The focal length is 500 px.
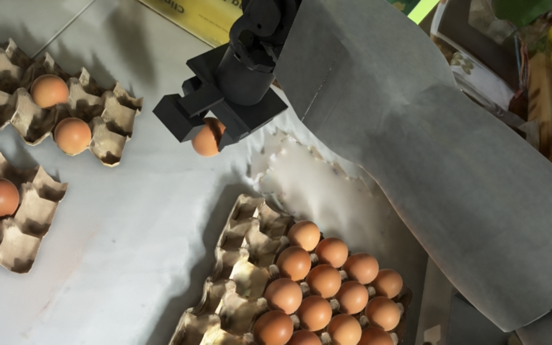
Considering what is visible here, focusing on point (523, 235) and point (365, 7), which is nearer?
point (523, 235)

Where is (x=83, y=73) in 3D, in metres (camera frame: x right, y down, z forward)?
(-0.262, -0.135, 0.672)

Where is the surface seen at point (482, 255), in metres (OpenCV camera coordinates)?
(0.129, 0.052, 0.309)

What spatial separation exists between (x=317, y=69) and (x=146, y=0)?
1.552 feet

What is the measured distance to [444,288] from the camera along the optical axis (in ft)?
2.344

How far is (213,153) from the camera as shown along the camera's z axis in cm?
61.0

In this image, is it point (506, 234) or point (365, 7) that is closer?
point (506, 234)

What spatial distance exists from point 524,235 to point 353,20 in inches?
7.52

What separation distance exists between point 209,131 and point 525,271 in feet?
1.268

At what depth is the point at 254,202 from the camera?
0.690 meters

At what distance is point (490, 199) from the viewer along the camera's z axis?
12.11 inches

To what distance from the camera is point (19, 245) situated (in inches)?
21.51

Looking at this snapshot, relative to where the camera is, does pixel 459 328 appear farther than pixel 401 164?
Yes

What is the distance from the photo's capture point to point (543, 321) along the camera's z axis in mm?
302

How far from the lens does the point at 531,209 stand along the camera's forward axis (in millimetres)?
299

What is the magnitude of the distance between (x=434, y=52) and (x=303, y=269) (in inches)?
13.51

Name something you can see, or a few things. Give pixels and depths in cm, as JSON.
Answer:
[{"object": "brown egg", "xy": [68, 132], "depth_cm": 58.8}, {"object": "small egg tray", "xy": [28, 112], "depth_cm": 61.6}]

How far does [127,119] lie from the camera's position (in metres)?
0.683
